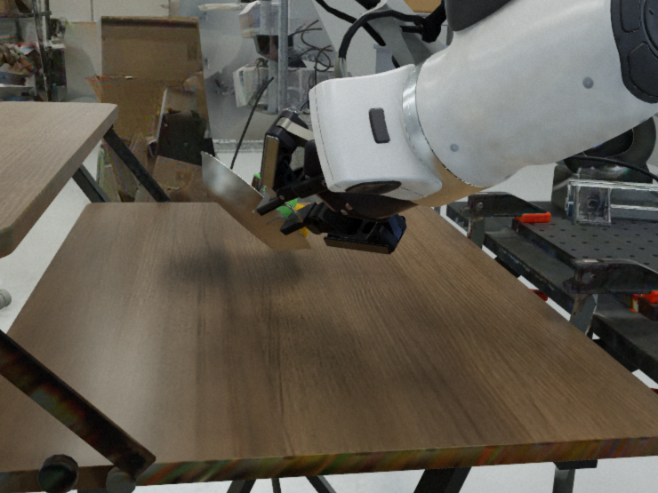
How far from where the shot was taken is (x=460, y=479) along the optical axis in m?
0.599

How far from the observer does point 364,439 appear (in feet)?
1.493

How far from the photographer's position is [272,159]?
1.867 feet

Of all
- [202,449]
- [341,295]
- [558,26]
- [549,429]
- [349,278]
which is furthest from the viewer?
[349,278]

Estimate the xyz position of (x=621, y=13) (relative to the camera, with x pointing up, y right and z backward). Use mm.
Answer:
(107, 134, -356)

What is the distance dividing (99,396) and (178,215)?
0.478m

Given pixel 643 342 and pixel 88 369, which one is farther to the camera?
pixel 643 342

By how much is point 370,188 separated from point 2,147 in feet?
1.091

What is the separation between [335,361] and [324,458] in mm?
124

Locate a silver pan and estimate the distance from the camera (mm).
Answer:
(226, 190), 684 mm

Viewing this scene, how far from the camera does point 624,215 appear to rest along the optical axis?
0.918m

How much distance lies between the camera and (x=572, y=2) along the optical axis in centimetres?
36.9

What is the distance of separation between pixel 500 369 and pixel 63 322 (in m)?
0.334

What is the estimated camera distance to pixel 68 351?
0.559 metres

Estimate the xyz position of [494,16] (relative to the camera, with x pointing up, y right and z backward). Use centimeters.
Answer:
(12.3, 8.9, -41.5)

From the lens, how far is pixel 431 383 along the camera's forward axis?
529 millimetres

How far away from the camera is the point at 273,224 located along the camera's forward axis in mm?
685

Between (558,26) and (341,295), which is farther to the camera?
(341,295)
